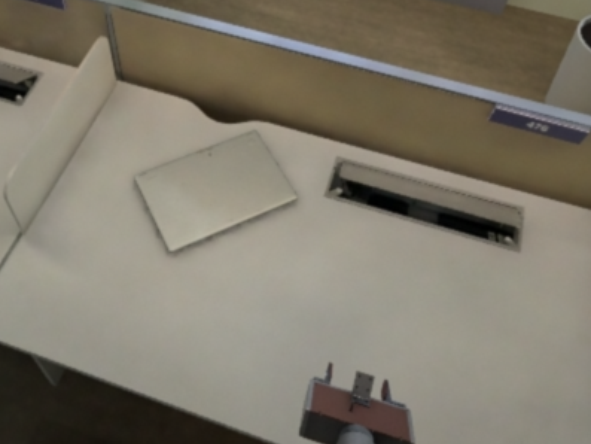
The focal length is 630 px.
Q1. what is distance of the silver closed laptop at (x=183, y=192) to the camera
A1. 5.3 ft.

Q2. What is the direct line distance between pixel (x=167, y=365) and the silver closed laptop at (x=183, y=192)?
A2. 1.4 ft.

Q3. What's the range from the camera to pixel (x=55, y=67)?
A3. 5.9 ft.

Q4. Check whether pixel (x=36, y=43) lies at a greater depth than pixel (x=210, y=248). Return a boolean.
A4. True

Q5. What's the camera's distance to pixel (x=521, y=236)?
A5. 5.5 ft.

